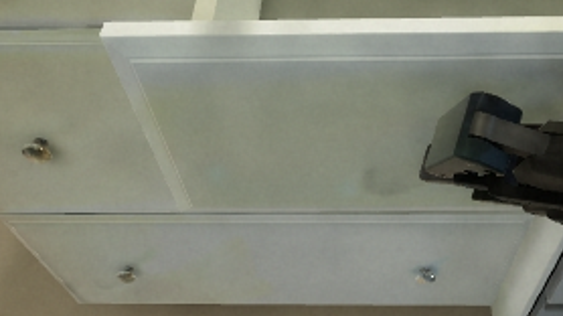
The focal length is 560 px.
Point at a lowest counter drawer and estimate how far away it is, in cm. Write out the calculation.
Location: (284, 246)
Edges: (36, 258), (513, 258)
Size in the image = 513 - 36 = 477 px
Physical size ≈ 73.7 cm
Distance = focal length * physical size / size in the image = 560 * 73.7 / 477 = 86.5 cm
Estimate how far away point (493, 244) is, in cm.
82.2
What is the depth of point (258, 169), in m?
0.35
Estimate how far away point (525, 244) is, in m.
0.84
